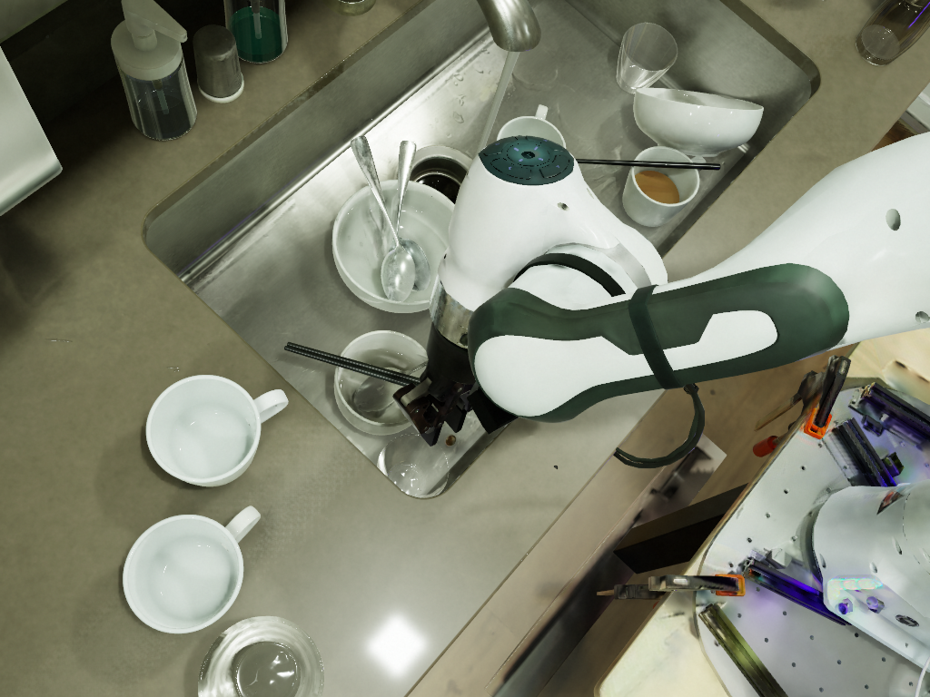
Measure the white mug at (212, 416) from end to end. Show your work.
True size ~ 8.9 cm
Endpoints: (175, 476), (234, 382)
Size in pixels = sqrt((234 - 175)**2 + (476 - 382)**2) = 111 px
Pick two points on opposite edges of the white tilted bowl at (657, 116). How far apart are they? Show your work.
True size ~ 15.2 cm
Endpoints: (634, 114), (754, 133)
Size in pixels = sqrt((754 - 634)**2 + (133 - 114)**2) = 121 px
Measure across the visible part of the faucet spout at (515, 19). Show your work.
True size ~ 4.3 cm
Endpoints: (490, 30), (533, 12)
Size in pixels = sqrt((533 - 490)**2 + (30 - 12)**2) = 47 px
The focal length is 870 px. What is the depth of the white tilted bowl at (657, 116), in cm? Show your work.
Depth = focal length * true size / size in pixels = 870 * 15.2 / 121 = 109.3 cm
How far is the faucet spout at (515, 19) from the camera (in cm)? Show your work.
Depth = focal length * true size / size in pixels = 870 * 4.3 / 47 = 79.6 cm
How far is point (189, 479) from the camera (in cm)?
69.6
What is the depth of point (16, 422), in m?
0.756
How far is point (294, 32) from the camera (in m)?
0.932
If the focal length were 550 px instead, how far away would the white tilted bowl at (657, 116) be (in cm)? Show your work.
Depth = focal length * true size / size in pixels = 550 * 15.2 / 121 = 69.1 cm
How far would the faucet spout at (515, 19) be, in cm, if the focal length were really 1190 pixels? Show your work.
Depth = focal length * true size / size in pixels = 1190 * 4.3 / 47 = 108.9 cm
